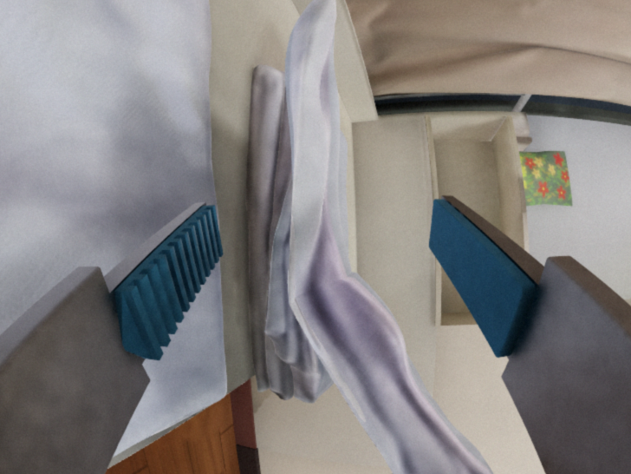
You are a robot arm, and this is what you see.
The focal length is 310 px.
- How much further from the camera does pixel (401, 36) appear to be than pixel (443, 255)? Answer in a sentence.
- Pixel (401, 36) is farther by 22.4in.
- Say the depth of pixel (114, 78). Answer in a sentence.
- I'd estimate 5.4in.
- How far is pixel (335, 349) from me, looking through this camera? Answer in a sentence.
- That's 4.1in.
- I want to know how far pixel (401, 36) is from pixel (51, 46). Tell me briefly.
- Just about 30.6in.
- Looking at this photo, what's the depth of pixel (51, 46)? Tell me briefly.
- Roughly 3.6in from the viewpoint.
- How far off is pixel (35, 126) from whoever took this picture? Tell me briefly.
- Looks like 3.7in.
